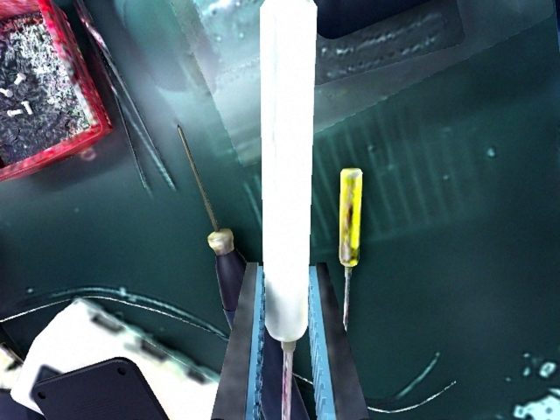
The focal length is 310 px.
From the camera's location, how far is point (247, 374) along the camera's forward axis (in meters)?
0.10

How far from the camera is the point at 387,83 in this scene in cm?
21.0

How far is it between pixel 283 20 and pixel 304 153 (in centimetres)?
4.4

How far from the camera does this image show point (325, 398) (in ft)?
0.30

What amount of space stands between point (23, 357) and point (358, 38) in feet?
1.36

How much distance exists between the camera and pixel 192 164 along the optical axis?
0.724 feet

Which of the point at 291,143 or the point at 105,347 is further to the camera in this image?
the point at 105,347

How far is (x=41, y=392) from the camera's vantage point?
0.811ft

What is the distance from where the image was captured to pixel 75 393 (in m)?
0.24

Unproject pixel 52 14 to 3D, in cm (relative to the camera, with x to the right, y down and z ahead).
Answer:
(-13.9, -12.0, 19.0)

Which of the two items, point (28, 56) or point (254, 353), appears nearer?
point (254, 353)

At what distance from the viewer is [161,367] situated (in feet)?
0.89

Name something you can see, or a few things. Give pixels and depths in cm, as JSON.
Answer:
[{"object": "small red parts bin", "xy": [61, 25], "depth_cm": 20.8}, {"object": "long white handled screwdriver", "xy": [290, 319], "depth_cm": 13.2}, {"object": "dark soldering iron", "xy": [228, 261], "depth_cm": 22.9}]

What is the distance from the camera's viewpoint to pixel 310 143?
11.7 centimetres

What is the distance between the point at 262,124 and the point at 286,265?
56 millimetres

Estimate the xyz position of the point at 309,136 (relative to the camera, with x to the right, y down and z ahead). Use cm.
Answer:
(1.1, -2.7, 11.5)

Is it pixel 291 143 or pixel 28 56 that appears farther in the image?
pixel 28 56

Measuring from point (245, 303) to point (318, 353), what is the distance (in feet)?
0.11
